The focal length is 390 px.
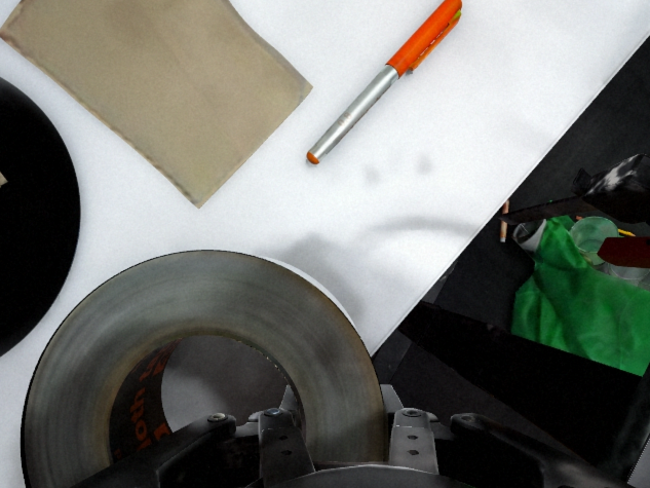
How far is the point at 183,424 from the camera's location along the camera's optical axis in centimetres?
23.4

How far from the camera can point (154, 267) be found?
16.2cm

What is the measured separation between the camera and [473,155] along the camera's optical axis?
0.25 metres

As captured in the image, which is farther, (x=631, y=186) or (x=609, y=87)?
(x=609, y=87)

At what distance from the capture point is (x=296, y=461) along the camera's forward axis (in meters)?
0.10

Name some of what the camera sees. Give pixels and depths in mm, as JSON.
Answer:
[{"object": "brown paper", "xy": [209, 114], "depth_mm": 242}, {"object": "grey tape roll", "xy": [203, 294], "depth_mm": 162}, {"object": "silver orange pen", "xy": [318, 149], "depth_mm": 235}]

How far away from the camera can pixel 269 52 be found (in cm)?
24.5

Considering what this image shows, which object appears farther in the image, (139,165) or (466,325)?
(466,325)

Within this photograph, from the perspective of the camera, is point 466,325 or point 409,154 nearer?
point 409,154

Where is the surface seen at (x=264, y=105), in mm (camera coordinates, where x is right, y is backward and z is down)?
(-38, -244, -86)

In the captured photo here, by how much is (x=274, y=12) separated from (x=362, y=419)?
0.24 m

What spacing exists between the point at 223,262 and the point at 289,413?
64 mm

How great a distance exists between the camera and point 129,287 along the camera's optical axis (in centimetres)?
16.2

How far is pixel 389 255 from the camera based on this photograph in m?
0.24

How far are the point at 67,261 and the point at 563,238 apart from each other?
0.94 meters

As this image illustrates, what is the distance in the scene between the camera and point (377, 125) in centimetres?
24.8

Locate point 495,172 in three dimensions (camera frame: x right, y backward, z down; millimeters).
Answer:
(108, -249, -46)

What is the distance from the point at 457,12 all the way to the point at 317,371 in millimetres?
229
